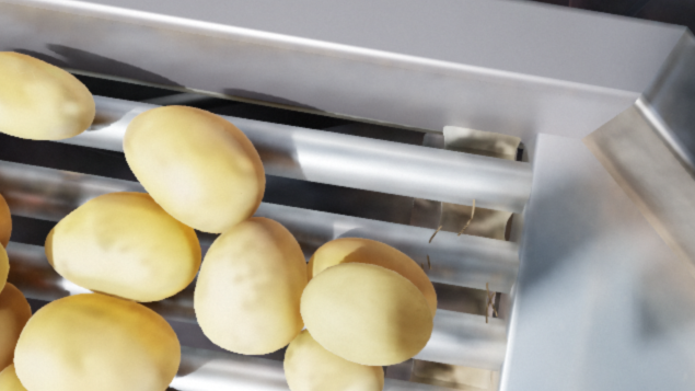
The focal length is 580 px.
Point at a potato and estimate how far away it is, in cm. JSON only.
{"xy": [253, 290], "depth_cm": 18.6}
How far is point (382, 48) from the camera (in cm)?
17.1
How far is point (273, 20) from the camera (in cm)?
17.2
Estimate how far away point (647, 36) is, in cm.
17.4
